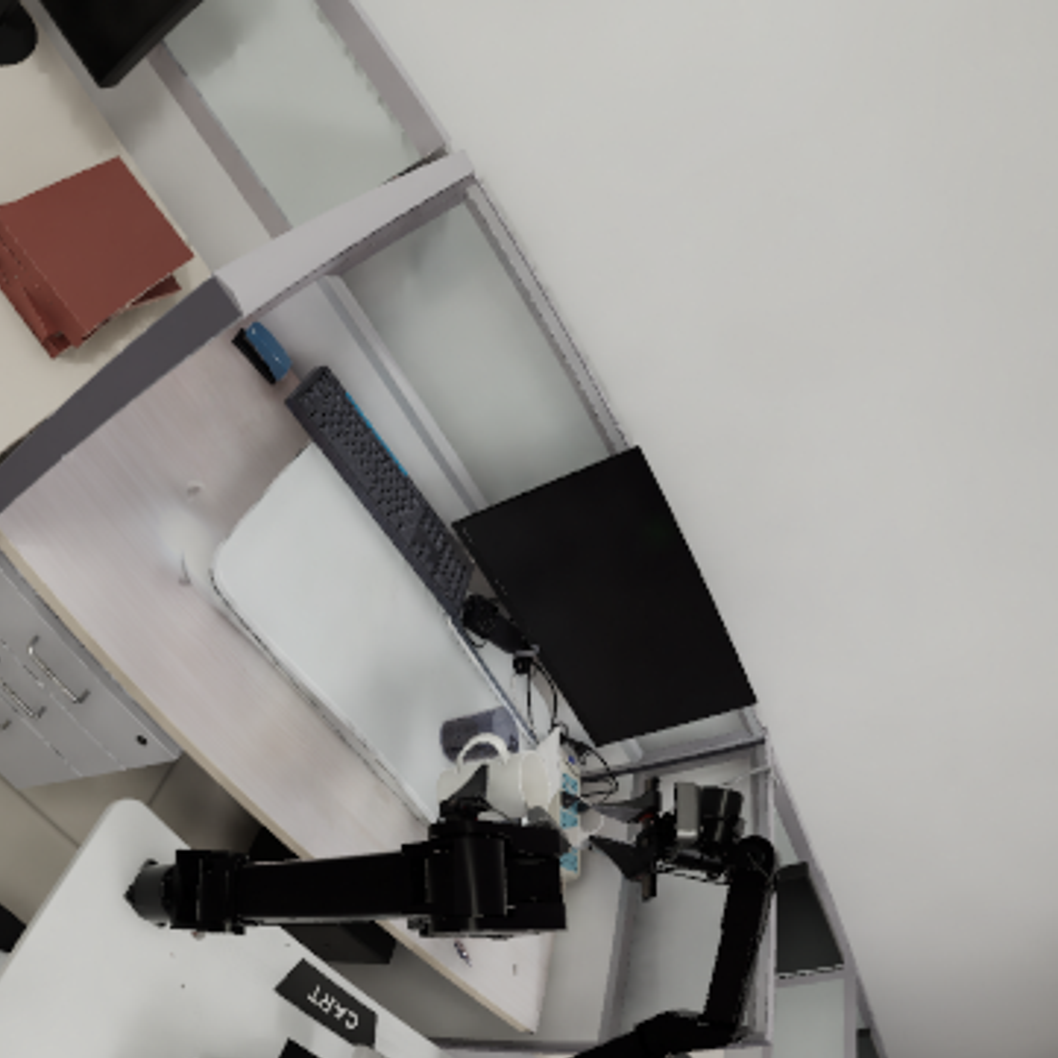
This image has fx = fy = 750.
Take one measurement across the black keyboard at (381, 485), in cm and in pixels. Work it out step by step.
True size ≈ 44.9 cm
Edge pixels: (302, 379), (465, 597)
Size in the image = sqrt((465 - 302)^2 + (597 - 379)^2) = 272 px
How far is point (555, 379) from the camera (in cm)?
109.9
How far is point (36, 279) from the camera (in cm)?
72.4
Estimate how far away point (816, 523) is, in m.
1.15
